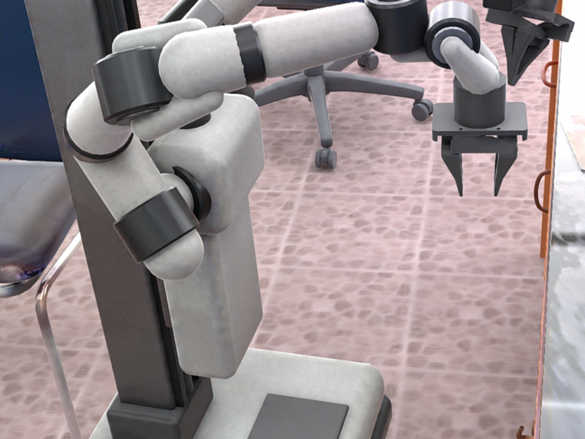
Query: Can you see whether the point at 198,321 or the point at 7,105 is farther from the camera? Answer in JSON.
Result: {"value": "point at 7,105"}
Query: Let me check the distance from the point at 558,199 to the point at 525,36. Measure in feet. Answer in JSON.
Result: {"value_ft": 0.7}
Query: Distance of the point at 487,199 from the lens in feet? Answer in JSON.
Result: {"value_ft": 8.7}
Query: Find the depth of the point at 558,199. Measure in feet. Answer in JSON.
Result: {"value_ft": 4.3}
